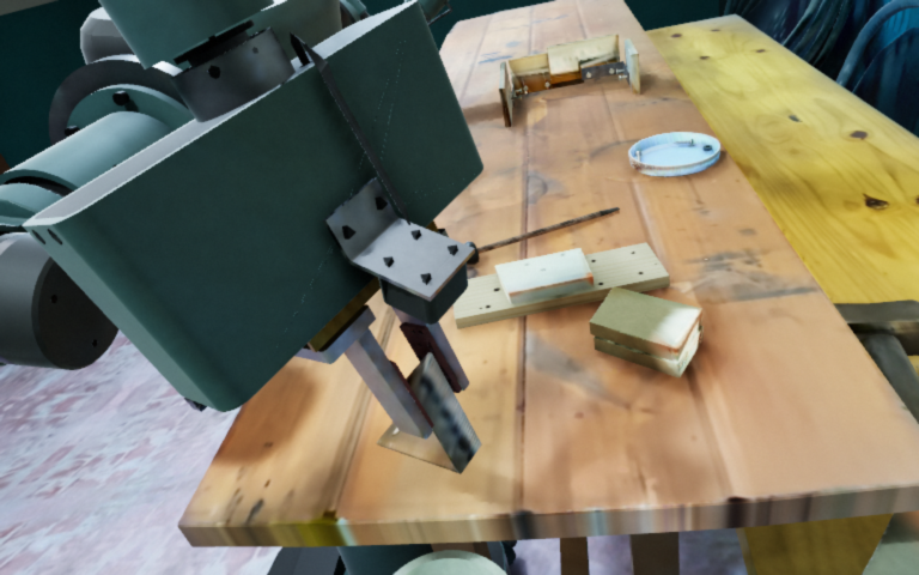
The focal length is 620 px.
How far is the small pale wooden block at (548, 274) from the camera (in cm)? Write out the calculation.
Actual size ≈ 7.5 cm
Edges: (501, 284), (589, 267)
Size in the image = √((589 - 501)² + (284 - 267)²) = 90 px
Depth = focal length · actual size / size in the image = 620 · 7.5 / 90 = 51.7 cm
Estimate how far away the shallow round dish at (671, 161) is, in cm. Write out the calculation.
Actual size ≈ 9.8 cm
Edges: (628, 154), (719, 154)
Size in the image = 719 - 628 = 91 px
Depth = focal length · actual size / size in the image = 620 · 9.8 / 91 = 66.8 cm
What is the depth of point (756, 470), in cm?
34.6
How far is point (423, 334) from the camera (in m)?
0.268
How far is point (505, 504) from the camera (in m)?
0.360
